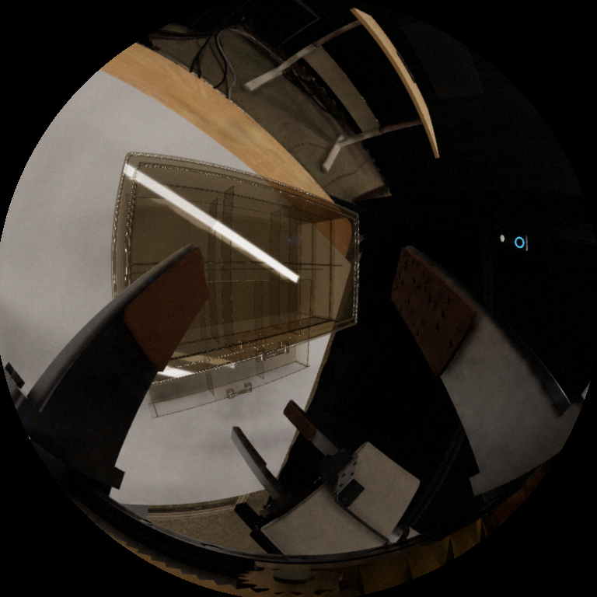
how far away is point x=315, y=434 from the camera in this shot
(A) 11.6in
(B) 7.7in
(B)
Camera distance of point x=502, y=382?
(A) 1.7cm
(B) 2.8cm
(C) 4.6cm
(B)
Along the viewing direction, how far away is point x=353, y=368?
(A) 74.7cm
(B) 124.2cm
(B)
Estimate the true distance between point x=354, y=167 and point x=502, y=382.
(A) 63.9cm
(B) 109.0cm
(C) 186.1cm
(C)
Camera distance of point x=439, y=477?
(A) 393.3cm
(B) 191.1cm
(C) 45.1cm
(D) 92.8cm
(C)
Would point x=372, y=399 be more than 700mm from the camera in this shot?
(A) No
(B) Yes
(B)
